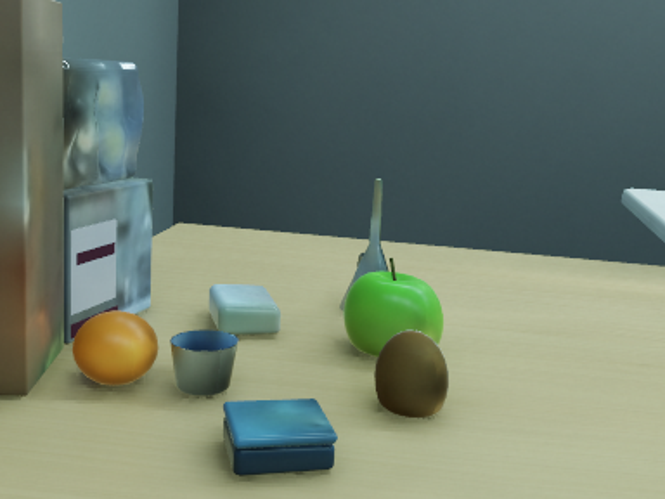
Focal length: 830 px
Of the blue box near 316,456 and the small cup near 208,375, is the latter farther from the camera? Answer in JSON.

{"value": true}

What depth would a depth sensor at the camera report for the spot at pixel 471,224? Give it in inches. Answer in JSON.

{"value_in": 108.3}

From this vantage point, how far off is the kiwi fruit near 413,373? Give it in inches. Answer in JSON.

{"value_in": 22.0}

